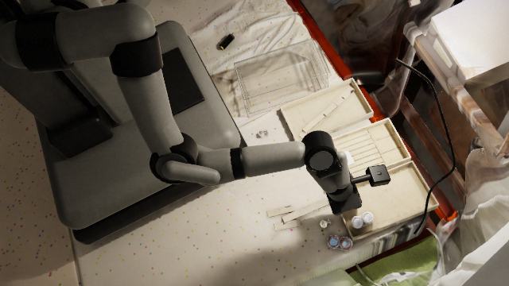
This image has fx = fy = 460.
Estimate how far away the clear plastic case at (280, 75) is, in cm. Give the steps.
Physical size ≈ 23.9 cm
Endpoints: (240, 88), (322, 62)
Size in pixels = √((322 − 240)² + (88 − 62)²) = 86 px
Distance from the camera = focal length × physical size / size in pixels = 460 × 23.9 / 86 = 127.8 cm
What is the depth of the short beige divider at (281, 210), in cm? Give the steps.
Physical size ≈ 6.8 cm
Endpoints: (267, 214), (293, 207)
Size in pixels = √((293 − 267)² + (214 − 207)²) = 27 px
Distance from the camera = focal length × physical size / size in pixels = 460 × 6.8 / 27 = 115.9 cm
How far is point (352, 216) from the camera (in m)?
1.126
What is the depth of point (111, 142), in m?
1.126
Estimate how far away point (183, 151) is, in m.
0.857
